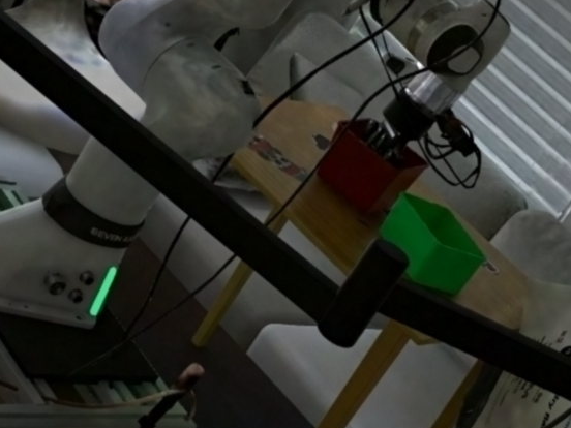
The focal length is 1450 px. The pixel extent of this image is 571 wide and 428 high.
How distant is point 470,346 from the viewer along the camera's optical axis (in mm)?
997

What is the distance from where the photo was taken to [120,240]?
6.058 ft

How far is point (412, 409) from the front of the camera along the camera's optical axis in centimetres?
300.8

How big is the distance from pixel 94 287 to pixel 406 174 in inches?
23.72

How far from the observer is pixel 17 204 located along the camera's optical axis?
2.07 meters

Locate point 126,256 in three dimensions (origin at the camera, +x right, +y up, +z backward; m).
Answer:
(-0.316, -0.086, -2.927)

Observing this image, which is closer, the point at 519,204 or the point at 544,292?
the point at 544,292

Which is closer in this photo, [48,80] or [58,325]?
[48,80]

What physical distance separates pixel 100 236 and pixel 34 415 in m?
0.26

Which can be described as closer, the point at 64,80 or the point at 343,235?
the point at 64,80

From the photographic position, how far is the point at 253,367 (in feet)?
9.26

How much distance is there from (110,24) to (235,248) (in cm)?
86.2

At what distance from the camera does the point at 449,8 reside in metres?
2.13

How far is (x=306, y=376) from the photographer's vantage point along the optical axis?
293.2cm

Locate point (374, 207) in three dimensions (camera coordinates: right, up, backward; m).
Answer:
(0.140, 0.011, -2.273)

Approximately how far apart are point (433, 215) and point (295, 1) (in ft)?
6.66

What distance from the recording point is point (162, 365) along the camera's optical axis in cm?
264.6
